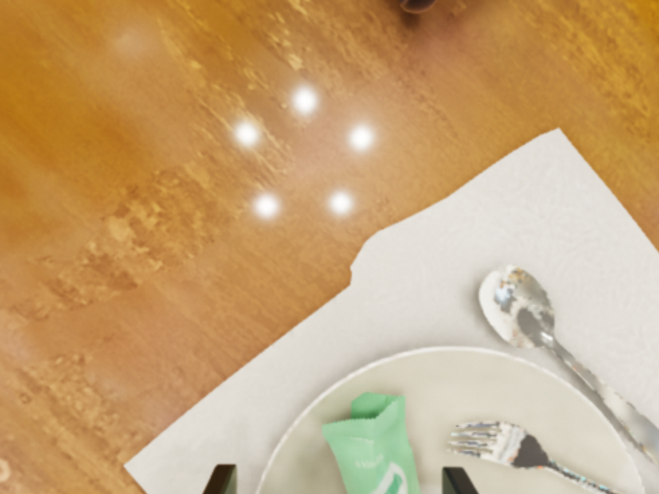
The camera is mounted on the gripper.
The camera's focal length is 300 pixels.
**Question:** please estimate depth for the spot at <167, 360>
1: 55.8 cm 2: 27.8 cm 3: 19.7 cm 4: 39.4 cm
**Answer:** 3: 19.7 cm

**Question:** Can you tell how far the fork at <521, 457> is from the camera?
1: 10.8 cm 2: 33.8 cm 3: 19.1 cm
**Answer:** 3: 19.1 cm

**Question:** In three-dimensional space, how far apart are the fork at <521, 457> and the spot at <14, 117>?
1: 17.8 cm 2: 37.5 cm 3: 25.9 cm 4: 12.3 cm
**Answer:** 2: 37.5 cm

